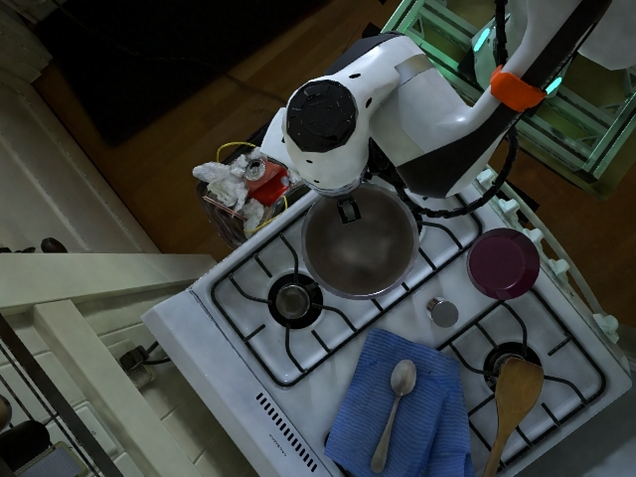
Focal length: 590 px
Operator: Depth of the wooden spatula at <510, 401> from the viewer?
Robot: Approximately 977 millimetres.
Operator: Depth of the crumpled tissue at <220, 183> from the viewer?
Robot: Approximately 1306 millimetres.
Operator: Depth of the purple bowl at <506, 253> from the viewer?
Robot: Approximately 1015 millimetres.
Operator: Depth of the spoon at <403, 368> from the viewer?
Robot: Approximately 986 millimetres.
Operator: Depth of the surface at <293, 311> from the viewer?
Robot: Approximately 1054 millimetres.
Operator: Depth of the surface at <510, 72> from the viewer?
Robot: Approximately 526 millimetres.
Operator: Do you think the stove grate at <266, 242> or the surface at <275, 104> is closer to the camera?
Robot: The stove grate at <266, 242>.
